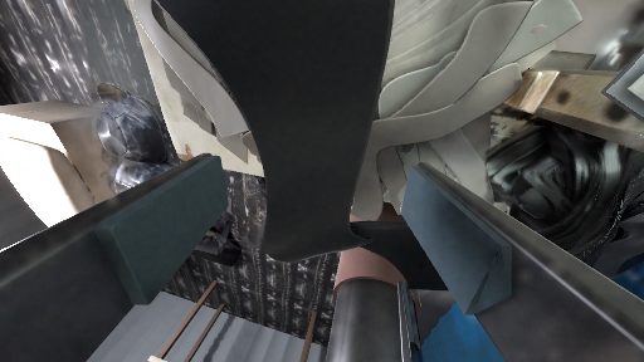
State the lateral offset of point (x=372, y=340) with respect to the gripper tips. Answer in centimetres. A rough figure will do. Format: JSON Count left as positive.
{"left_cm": -8}
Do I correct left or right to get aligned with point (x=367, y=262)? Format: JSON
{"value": "right"}
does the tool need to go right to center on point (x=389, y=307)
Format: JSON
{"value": true}
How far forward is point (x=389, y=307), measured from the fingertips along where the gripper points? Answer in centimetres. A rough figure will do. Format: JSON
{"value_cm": 15}
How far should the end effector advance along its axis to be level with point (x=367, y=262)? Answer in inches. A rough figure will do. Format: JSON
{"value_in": 9}
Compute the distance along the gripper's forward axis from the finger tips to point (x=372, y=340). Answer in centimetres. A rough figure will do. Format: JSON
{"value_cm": 10}
